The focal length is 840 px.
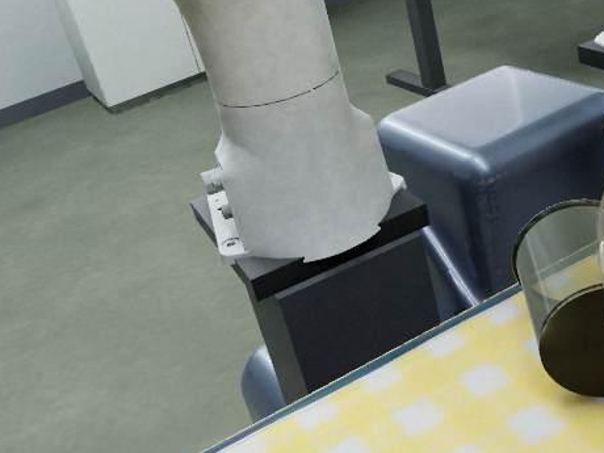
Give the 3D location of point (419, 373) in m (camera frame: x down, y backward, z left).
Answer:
(0.101, -0.576, -0.081)

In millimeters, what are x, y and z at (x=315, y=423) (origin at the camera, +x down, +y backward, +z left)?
(130, -560, -10)

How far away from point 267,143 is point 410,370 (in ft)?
0.73

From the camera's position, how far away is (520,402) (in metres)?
0.53

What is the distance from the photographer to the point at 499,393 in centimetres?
53.8

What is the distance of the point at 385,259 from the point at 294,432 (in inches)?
8.71

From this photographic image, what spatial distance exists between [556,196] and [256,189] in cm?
30.8

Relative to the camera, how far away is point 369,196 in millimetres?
729

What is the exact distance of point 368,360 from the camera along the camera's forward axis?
0.77 meters

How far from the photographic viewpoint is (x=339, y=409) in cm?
56.6

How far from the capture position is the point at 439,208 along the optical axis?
2.796 ft

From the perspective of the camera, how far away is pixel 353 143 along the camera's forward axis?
715 mm

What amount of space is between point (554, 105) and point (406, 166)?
6.43 inches

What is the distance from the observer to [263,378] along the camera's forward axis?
1.20 meters

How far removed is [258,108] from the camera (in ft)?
2.20

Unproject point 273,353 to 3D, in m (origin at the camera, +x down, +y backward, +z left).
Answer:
(0.129, -0.860, 0.028)

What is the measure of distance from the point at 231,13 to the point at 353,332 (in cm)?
29.8
